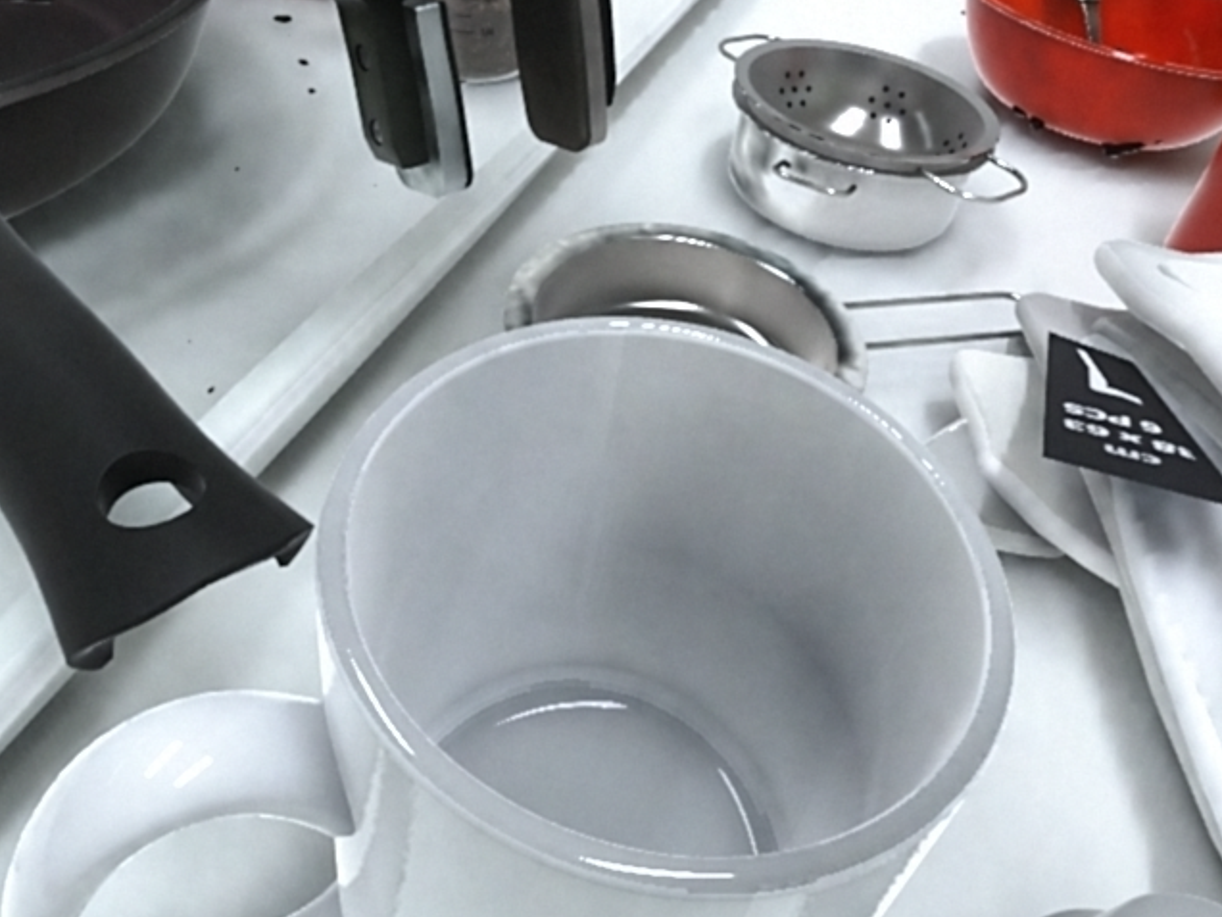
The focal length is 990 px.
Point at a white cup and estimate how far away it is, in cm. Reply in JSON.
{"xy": [598, 879], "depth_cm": 8.6}
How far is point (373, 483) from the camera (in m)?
0.12
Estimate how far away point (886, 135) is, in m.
0.41
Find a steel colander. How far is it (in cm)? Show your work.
Position in the image: (944, 123)
Endpoints: (733, 64), (993, 147)
Apparent size = √((993 - 733)² + (147 - 64)²) = 273 px
Real size ≈ 9.8 cm
Depth = focal length · real size / apparent size = 990 · 9.8 / 273 = 35.5 cm
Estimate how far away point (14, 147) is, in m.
0.27
